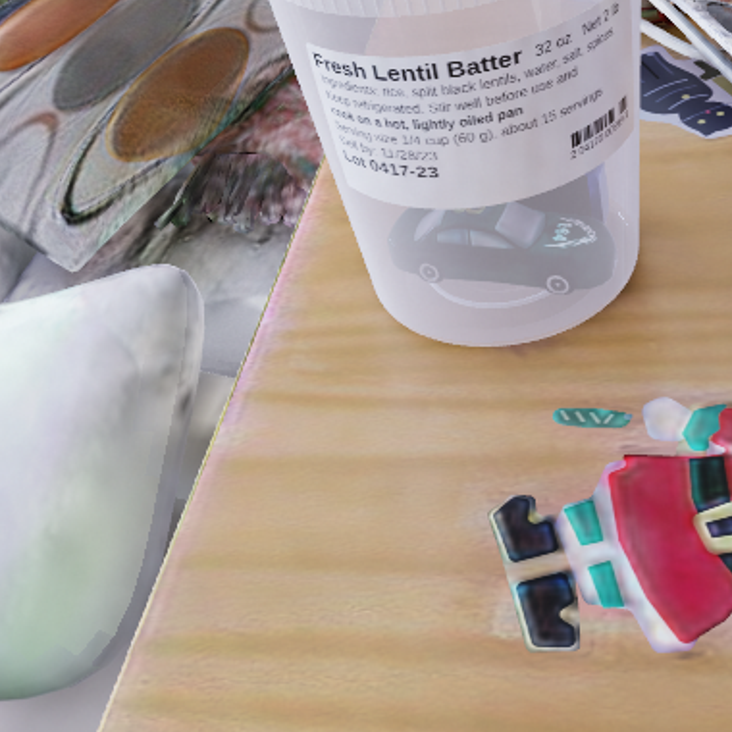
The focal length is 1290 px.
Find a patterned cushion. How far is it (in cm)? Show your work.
Location: (137, 58)
Edges: (7, 2), (175, 174)
Apparent span = sqrt((175 - 7)**2 + (174 - 2)**2) = 240 px
Real span ~ 27.7 cm
Depth = focal length * real span / apparent span = 1290 * 27.7 / 240 = 148.9 cm
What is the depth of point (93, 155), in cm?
135.3
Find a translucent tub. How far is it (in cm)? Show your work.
Location: (457, 162)
Edges: (287, 51), (639, 68)
Apparent span = sqrt((639 - 287)**2 + (68 - 51)**2) = 352 px
Real span ~ 9.6 cm
Depth = focal length * real span / apparent span = 1290 * 9.6 / 352 = 35.2 cm
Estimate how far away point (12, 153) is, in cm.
133.3
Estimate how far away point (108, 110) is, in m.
1.379
